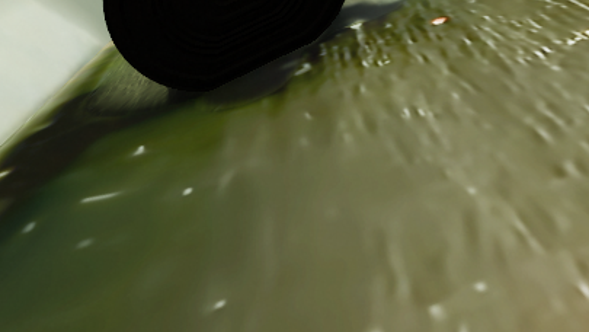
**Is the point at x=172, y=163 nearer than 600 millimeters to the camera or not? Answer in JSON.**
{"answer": true}

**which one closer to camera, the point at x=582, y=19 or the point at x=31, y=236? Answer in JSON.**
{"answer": "point at x=582, y=19"}

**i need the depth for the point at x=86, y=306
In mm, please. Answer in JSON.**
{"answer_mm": 282}

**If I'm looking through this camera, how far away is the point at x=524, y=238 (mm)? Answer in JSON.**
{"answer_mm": 175}

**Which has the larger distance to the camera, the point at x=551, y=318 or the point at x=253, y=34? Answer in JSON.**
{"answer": "point at x=253, y=34"}

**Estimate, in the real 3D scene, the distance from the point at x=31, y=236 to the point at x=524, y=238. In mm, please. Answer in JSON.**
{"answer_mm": 391}

